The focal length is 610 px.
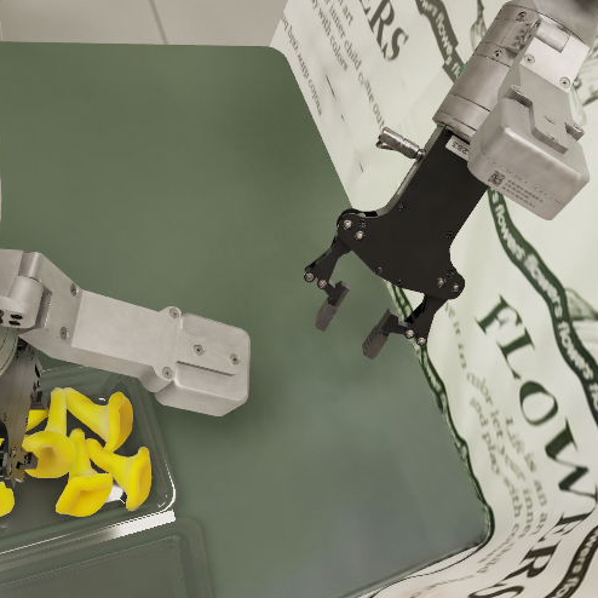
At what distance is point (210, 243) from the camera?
606mm

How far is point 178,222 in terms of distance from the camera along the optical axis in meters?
0.604

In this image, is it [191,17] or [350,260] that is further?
[191,17]

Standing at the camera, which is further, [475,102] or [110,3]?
[110,3]

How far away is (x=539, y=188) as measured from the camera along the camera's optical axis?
9.50 inches

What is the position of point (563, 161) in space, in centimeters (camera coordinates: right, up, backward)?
(10.2, 5.3, -23.5)

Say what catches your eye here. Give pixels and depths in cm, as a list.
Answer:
- yellow mushroom (52, 438): 44.7 cm

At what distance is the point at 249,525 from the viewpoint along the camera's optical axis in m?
0.509

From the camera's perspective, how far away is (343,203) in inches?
27.13

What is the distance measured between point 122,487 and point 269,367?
170 millimetres

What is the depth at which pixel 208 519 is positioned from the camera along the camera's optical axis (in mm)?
499

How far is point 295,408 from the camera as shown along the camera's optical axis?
56.6 centimetres

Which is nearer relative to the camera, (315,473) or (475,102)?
(475,102)

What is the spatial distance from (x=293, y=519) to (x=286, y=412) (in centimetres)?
9.3

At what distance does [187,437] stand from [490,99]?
35.6 cm

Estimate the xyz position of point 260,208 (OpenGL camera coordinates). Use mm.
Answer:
(-41, 97, -646)

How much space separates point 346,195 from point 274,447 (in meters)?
0.304

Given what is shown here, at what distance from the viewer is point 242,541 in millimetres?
502
